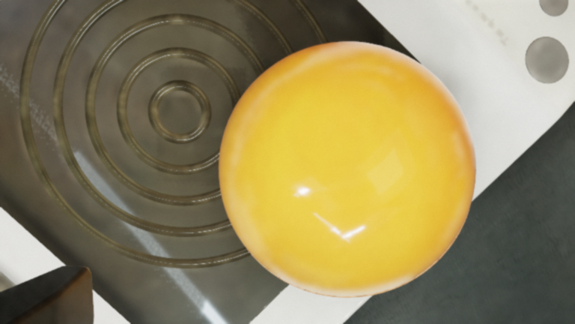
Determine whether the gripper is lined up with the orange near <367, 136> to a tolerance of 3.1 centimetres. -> yep
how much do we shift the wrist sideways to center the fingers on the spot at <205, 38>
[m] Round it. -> 0.03 metres left
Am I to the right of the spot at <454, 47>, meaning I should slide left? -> nope
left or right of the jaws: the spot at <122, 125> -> left
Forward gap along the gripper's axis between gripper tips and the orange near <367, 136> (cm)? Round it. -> around 4 centimetres
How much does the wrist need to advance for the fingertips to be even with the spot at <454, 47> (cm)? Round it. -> around 9 centimetres
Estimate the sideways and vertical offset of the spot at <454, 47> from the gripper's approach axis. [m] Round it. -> 0.04 metres right, 0.03 metres up
